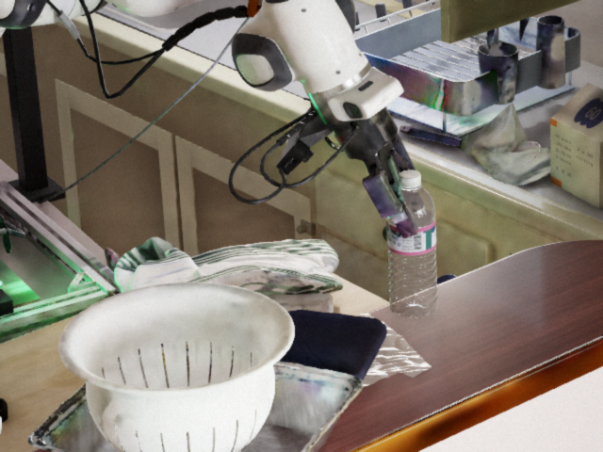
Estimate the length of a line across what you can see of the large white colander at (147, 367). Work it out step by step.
Actual size ≈ 23.0 cm
Opposite edges: (67, 367), (272, 367)
Size in pixels = 272 - 67 = 205 px
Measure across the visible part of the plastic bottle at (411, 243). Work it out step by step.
Actual size ≈ 17.3 cm
Opposite edges: (410, 188), (413, 316)
Size in pixels = √((413 - 410)² + (316 - 188)²) = 128 px
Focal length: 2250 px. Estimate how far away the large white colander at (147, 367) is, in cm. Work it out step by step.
Distance = focal length · actual size / size in pixels = 2250 · 23.0 / 205 = 252.4 cm
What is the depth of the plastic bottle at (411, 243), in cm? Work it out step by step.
Distance = focal length · actual size / size in pixels = 2250 · 17.3 / 128 = 304.1 cm
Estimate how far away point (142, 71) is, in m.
3.002
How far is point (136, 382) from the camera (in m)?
2.685
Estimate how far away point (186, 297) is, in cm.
267.8
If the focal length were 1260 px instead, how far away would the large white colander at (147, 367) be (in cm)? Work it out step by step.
Distance = focal length · actual size / size in pixels = 1260 · 23.0 / 205 = 141.4 cm
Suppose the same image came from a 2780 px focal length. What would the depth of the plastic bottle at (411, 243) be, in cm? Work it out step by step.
Distance = focal length · actual size / size in pixels = 2780 · 17.3 / 128 = 375.7 cm
